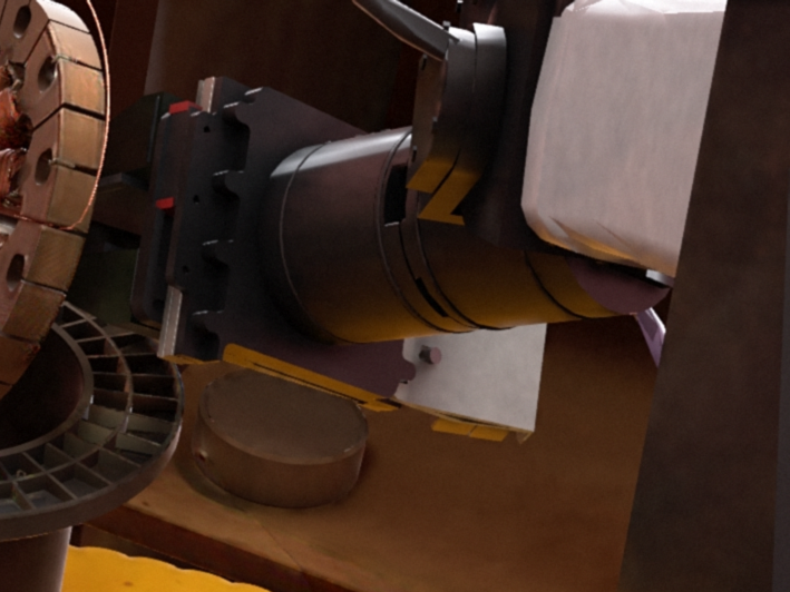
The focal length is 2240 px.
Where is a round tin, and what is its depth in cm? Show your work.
Position in the image: (236, 428)
Edges: (196, 418), (359, 468)
Size in pixels = √((359 - 196)² + (468 - 418)²) = 170 px
True size ≈ 8.1 cm
Distance from the camera = focal length × true size / size in pixels = 2240 × 8.1 / 170 = 106.7 cm
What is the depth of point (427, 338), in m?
0.66
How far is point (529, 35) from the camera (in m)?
0.47
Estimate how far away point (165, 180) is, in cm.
61.7
